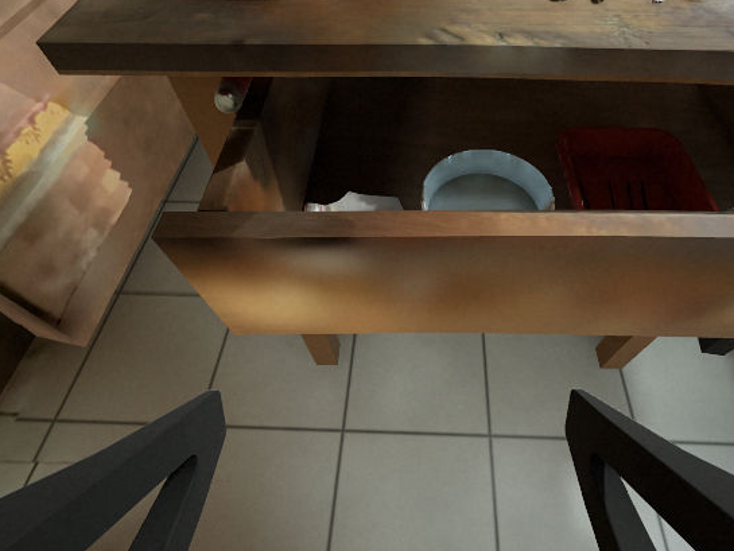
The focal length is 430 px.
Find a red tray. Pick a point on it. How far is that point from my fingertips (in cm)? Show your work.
Where the fingertips would meet: pixel (396, 409), depth ≈ 11.1 cm
Red tray: pixel (616, 165), depth ≈ 48.0 cm
Ahead = object depth - fingertip depth = 48.0 - 11.1 = 36.9 cm
Right of the fingertips ≈ 23.1 cm
Down from the fingertips ≈ -12.0 cm
Total distance = √(ahead² + right² + down²) = √(36.9² + 23.1² + (-12.0)²) = 45.2 cm
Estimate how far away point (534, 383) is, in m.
0.978
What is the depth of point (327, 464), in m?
0.878
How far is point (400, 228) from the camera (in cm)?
25.9
